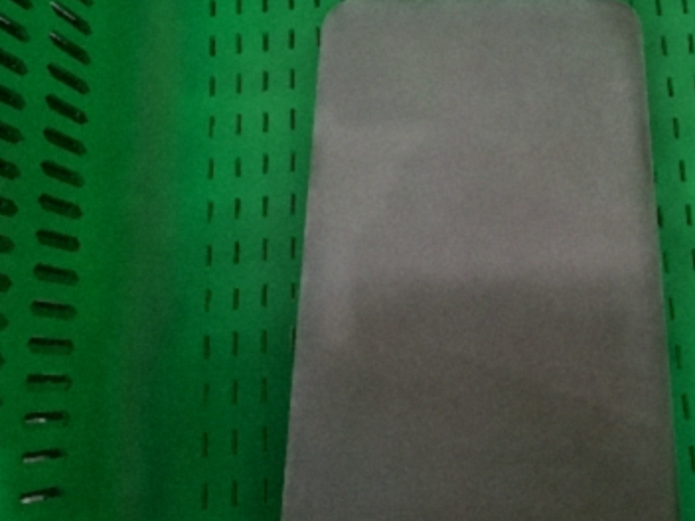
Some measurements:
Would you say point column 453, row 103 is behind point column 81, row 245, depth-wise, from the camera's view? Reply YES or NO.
NO
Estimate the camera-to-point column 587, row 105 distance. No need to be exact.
About 0.09 m.
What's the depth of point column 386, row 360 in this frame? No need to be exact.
Close to 0.09 m.
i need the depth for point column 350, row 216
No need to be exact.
Point column 350, row 216 sits about 0.10 m away.
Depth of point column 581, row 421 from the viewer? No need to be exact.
I'd say 0.07 m.
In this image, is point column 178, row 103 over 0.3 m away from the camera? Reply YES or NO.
NO
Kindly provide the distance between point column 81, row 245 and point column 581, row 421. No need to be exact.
Best guess: 0.11 m.
